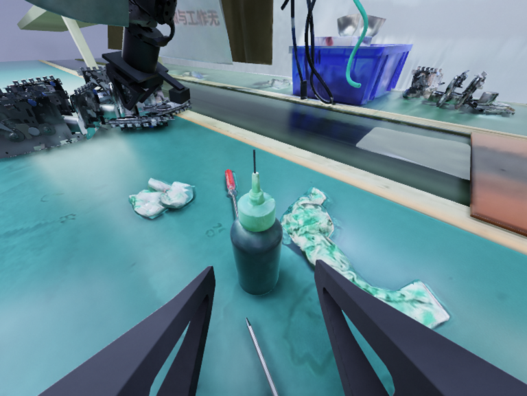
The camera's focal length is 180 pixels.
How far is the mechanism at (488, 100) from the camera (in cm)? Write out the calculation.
Physical span ≈ 5.4 cm
Endpoints: (488, 111), (489, 91)
Apparent span = √((489 − 488)² + (111 − 91)²) = 20 px
Depth = focal length × physical span ÷ apparent span = 180 × 5.4 ÷ 20 = 48.6 cm
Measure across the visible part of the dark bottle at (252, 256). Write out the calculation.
Physical span ≈ 3.2 cm
Endpoints: (233, 256), (280, 256)
Apparent span = 280 − 233 = 47 px
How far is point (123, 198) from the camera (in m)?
0.240
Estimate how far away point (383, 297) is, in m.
0.133
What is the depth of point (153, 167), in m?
0.299
